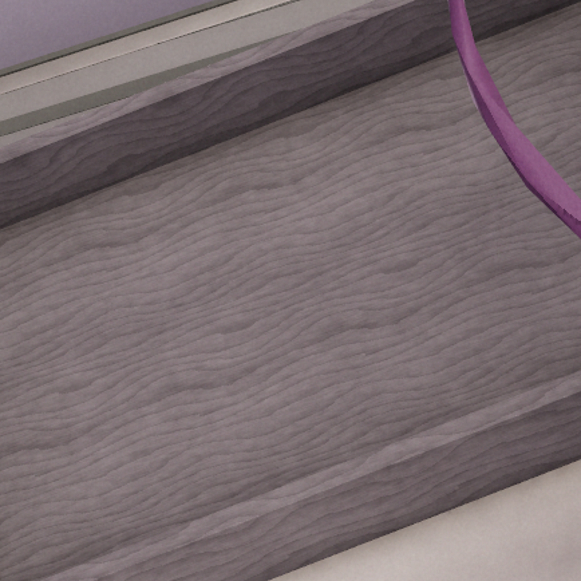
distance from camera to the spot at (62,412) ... 112 centimeters.
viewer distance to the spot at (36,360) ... 114 centimeters.
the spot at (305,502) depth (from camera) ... 103 centimeters.
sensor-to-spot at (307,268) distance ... 113 centimeters.
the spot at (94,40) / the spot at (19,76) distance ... 3 centimeters.
